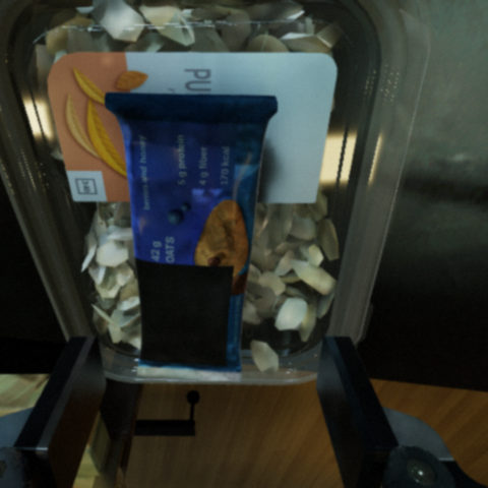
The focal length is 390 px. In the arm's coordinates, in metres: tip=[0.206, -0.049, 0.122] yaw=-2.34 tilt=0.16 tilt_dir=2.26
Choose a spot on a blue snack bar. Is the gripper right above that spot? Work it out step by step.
Blue snack bar: pixel (185, 325)
Spot straight below the gripper: (214, 282)
Offset right in the image ≈ -0.012 m
Offset up in the image ≈ -0.025 m
Image right, in the arm's axes = (cos(yaw), sin(yaw)) = (cos(-2.34), sin(-2.34)) = (-0.696, -0.718)
Image up, in the arm's axes = (-sin(yaw), cos(yaw)) = (0.718, -0.696)
Move = offset right · image right + offset up · image up = -0.012 · (-0.696, -0.718) + (-0.025) · (0.718, -0.696) = (-0.010, 0.026) m
Goal = tip + move = (0.206, -0.049) + (-0.010, 0.026) = (0.196, -0.023) m
Distance to move = √((-0.010)² + 0.026²) = 0.028 m
Lined up (within 0.02 m)? 0.028 ≥ 0.02, so no
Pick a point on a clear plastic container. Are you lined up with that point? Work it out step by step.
Clear plastic container: pixel (417, 26)
Spot straight below the gripper: (214, 282)
Offset right in the image ≈ 0.057 m
Offset up in the image ≈ 0.086 m
Image right, in the arm's axes = (cos(yaw), sin(yaw)) = (cos(-2.34), sin(-2.34)) = (-0.696, -0.718)
Image up, in the arm's axes = (-sin(yaw), cos(yaw)) = (0.718, -0.696)
Move = offset right · image right + offset up · image up = 0.057 · (-0.696, -0.718) + 0.086 · (0.718, -0.696) = (0.022, -0.101) m
Goal = tip + move = (0.206, -0.049) + (0.022, -0.101) = (0.228, -0.150) m
Distance to move = √(0.022² + (-0.101)²) = 0.103 m
Lined up (within 0.02 m)? 0.103 ≥ 0.02, so no
